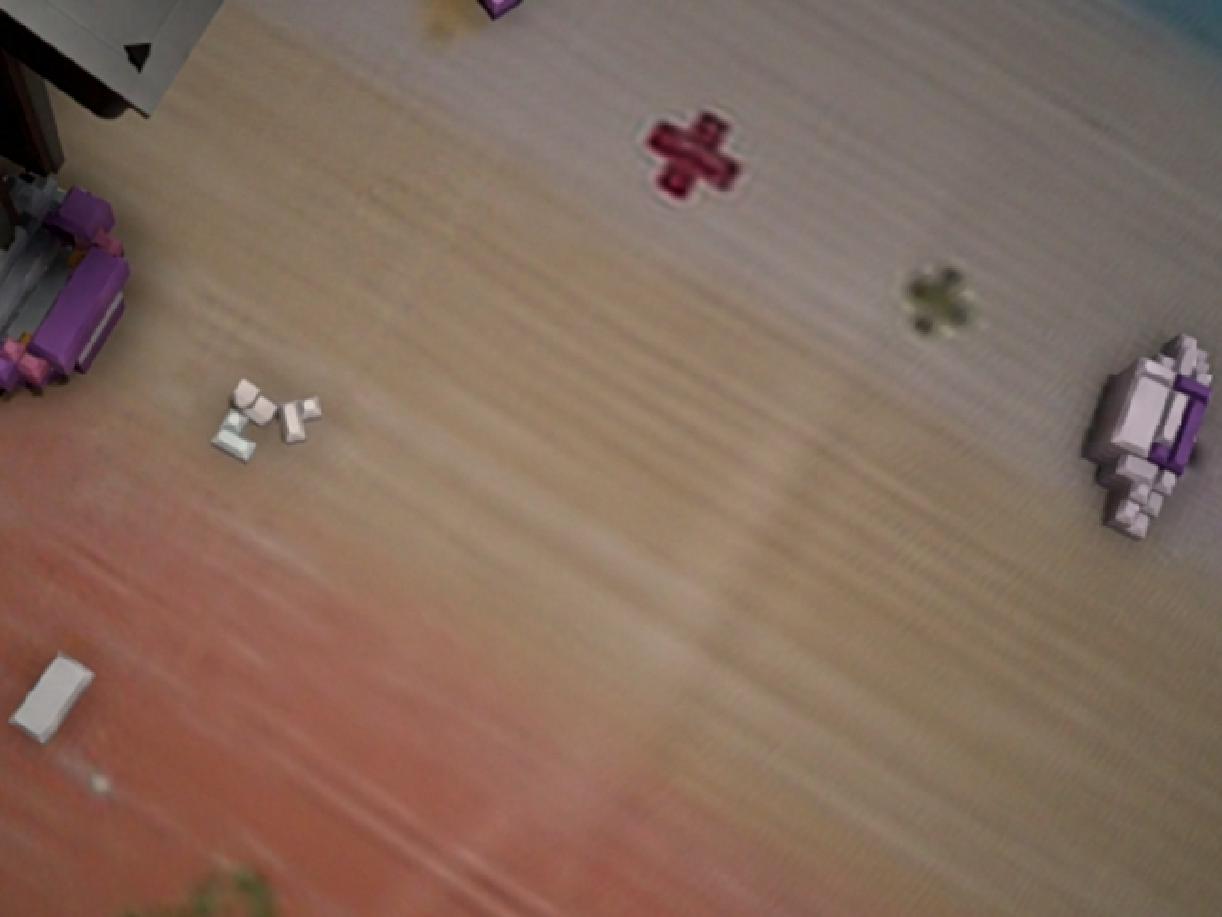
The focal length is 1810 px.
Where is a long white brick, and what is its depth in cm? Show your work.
Location: (46, 697)
Opposite edges: (26, 733), (77, 662)
Apparent size = √((77 − 26)² + (733 − 662)²) = 87 px
Physical size ≈ 1.6 cm
Depth = focal length × physical size ÷ apparent size = 1810 × 1.6 ÷ 87 = 33.3 cm
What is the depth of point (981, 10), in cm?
39.9
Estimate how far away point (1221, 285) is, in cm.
38.9
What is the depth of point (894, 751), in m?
0.359
